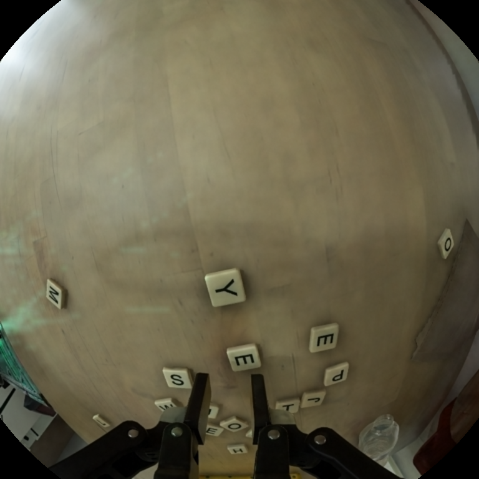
Laterally, the brown paper at x=430, y=342 lies away from the gripper tips by 19.8 cm right.
The straight-line distance between the gripper tips and the surface at x=37, y=236 is 17.6 cm.
The gripper's remaining advance to be level with the surface at x=133, y=279 is 1.8 cm.
Ignoring sideways offset, the brown paper at x=430, y=342 is ahead of the fingertips along the gripper's axis by 2.0 cm.
The fingertips would draw level with the surface at x=234, y=299 after a forward move of 1.4 cm.
In the camera picture, the jaws need to travel toward the surface at x=133, y=279 by going up.
Relative to the end effector, the surface at x=133, y=279 falls on the left.
Before approaching the surface at x=234, y=299, the arm must first move 0.3 cm right and 5.1 cm up.
